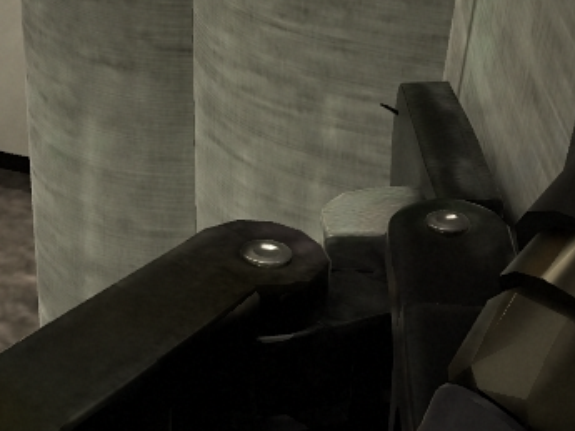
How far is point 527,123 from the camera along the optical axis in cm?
13.0

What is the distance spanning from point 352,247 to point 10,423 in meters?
0.05

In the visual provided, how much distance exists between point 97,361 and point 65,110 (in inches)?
10.21

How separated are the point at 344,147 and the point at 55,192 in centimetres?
14.9

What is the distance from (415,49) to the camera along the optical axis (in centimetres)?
23.7

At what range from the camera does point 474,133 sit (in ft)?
0.50

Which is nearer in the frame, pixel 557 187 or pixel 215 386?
pixel 557 187

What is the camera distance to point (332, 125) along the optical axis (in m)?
0.26

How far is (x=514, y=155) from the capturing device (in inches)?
5.34

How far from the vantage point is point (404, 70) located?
24.1 centimetres

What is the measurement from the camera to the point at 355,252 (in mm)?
131

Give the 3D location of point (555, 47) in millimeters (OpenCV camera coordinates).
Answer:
(25, -16, 121)

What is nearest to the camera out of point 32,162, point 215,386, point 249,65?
point 215,386

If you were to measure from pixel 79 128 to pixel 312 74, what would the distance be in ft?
0.42

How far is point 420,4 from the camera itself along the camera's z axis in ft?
0.76

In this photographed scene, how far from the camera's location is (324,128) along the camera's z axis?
0.26m

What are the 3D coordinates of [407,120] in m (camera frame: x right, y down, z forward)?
(0.015, -0.012, 0.159)

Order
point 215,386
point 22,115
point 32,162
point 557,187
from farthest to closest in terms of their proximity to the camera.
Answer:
point 22,115 → point 32,162 → point 215,386 → point 557,187

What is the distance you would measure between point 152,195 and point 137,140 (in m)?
0.02

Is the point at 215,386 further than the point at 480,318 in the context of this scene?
Yes

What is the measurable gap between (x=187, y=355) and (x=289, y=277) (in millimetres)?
14

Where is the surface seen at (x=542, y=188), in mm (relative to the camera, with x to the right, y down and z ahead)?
(25, -3, 127)
